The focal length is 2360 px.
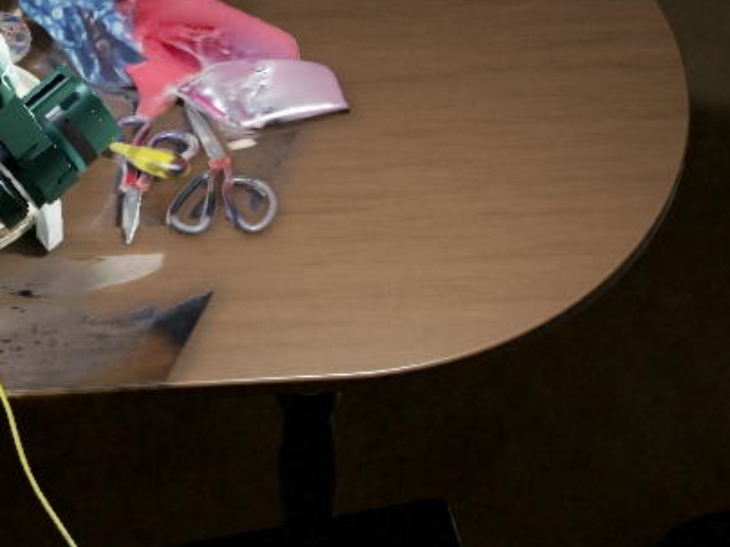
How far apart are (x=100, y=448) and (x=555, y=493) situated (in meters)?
0.602

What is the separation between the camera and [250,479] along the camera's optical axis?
10.137 ft

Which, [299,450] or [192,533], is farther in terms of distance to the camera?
[192,533]

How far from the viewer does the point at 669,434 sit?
314.9 centimetres

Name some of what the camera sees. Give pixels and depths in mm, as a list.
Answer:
- scissors [132,208]: 2370 mm
- crumpled red sheet [174,17]: 2454 mm
- blue patterned fabric [116,53]: 2439 mm

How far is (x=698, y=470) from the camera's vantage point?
311.2 centimetres

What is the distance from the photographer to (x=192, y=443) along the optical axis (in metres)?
3.125

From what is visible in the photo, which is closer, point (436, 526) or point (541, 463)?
point (436, 526)

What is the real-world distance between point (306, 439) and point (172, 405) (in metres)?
0.724

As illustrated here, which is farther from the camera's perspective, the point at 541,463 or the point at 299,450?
the point at 541,463

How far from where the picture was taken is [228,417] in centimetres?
315.3

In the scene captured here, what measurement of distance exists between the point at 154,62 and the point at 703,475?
41.67 inches

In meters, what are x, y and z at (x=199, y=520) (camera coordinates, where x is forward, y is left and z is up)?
(3.046, 0.213, -0.319)

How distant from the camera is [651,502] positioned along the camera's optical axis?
307.7 centimetres

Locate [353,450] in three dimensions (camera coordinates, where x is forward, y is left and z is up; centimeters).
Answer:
(312.2, 1.6, -23.4)

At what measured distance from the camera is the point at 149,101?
2.448m

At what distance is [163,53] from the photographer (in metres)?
2.441

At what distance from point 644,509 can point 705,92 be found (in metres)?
0.774
